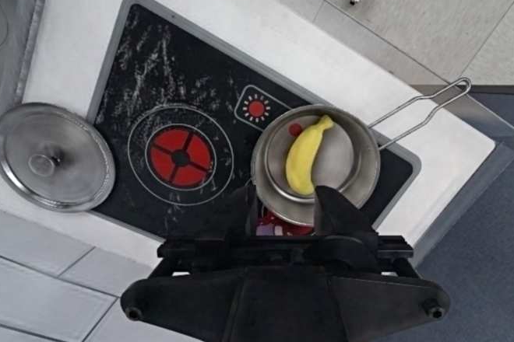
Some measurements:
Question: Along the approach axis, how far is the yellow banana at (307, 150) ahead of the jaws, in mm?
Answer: 41

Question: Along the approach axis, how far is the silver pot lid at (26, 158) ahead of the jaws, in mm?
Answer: 53

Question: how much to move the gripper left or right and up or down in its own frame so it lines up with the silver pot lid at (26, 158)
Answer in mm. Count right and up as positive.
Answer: -220, 16

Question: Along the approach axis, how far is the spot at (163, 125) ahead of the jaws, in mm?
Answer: 56

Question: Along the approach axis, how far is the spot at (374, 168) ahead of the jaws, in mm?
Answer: 36

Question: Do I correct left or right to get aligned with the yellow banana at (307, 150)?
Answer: right

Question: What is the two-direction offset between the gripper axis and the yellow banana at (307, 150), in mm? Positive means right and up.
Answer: 17, 26

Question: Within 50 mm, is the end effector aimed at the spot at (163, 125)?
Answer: No.

